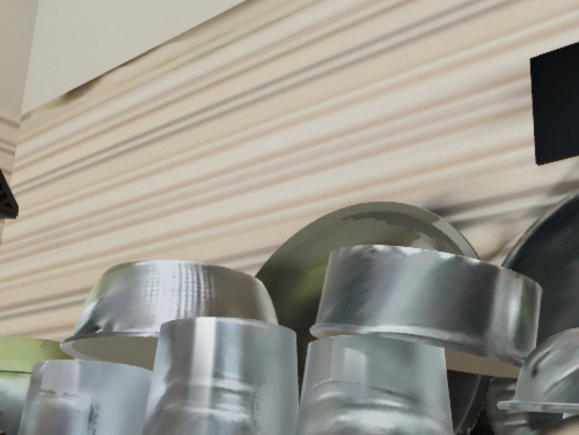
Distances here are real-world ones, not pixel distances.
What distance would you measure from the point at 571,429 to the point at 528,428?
1.616ft

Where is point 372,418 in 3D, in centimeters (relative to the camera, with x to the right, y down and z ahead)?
(5.0, 12.0, 47.3)

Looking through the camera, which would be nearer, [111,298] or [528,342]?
[528,342]

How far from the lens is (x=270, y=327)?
580 millimetres

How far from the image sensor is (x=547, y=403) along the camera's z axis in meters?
0.40

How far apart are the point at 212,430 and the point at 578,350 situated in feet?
0.83

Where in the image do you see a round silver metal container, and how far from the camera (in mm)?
(476,312), 456 mm

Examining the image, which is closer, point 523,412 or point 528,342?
point 528,342

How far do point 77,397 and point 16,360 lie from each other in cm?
13.0

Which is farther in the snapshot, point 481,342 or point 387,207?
point 387,207

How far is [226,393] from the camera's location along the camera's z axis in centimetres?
54.9

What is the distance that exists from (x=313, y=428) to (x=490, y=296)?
13.5 cm

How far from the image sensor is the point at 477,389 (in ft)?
1.98

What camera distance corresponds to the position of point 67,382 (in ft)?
2.30

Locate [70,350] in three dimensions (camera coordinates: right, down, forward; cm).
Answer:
(-20.0, 12.1, 71.6)

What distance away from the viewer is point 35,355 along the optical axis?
0.80 metres

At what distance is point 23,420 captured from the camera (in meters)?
0.71

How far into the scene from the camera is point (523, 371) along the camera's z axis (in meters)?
0.45
